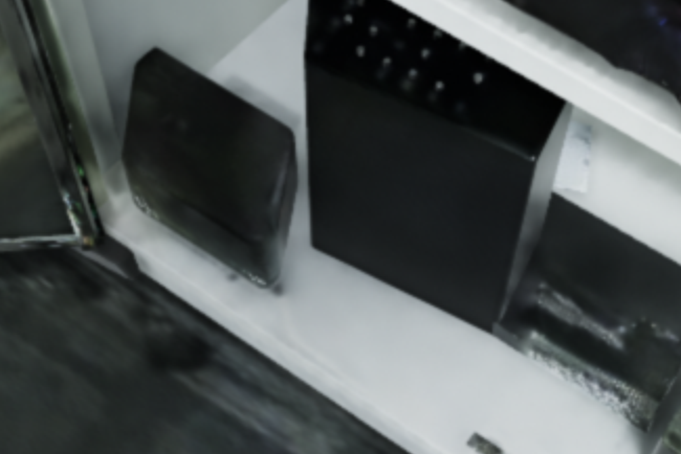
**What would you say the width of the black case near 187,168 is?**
For the black case near 187,168, the width is 153 mm.

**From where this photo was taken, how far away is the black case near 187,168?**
The estimated depth of the black case near 187,168 from the camera is 947 mm.

